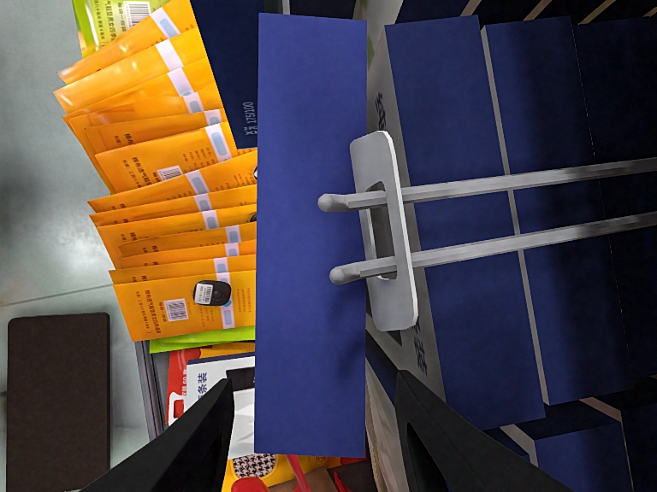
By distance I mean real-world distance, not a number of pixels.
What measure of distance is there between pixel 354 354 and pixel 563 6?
0.184 m

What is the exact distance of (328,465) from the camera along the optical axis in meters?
0.567

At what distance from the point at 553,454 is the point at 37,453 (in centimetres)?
79.6

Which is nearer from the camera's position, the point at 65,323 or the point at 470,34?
the point at 470,34

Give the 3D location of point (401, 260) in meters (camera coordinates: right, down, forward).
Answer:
(0.016, 0.003, 0.079)

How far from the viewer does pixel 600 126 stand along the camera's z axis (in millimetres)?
125

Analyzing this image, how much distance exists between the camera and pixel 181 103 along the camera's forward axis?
1.307 feet

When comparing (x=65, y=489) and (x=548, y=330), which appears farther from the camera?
(x=65, y=489)

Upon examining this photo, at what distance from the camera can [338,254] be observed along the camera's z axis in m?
0.102

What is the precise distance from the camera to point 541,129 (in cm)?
11.7

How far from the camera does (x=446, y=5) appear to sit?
0.150 meters

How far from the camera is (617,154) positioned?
0.126 metres

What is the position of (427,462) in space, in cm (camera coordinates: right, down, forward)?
(2.6, 5.7, 9.4)

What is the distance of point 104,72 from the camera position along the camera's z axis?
393 millimetres

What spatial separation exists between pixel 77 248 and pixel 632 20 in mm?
771
